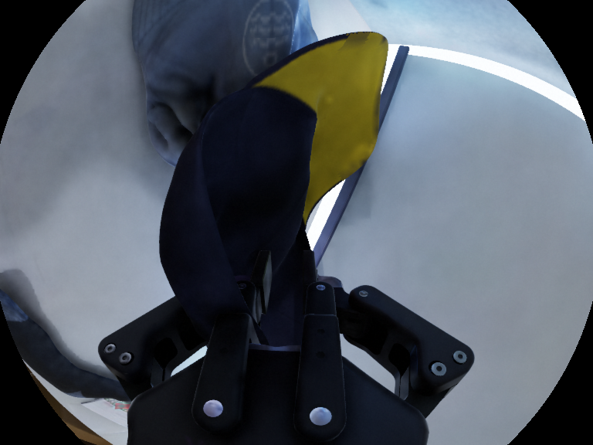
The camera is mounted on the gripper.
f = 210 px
How far is point [157, 351] from me, looking through this camera (mm)?
67

Is point [318, 111] more in the foreground than point [190, 340]?
No

For this image, determine the depth of point [160, 191]. (Unit: mm)
145

Straight-line distance, point [510, 137] to point [214, 178] (mm)?
273

Along the viewing direction, how far away is point [360, 96] (mm)?
146

Is point [214, 178] farther from the camera than point [510, 137], or is it the other way around?
point [510, 137]

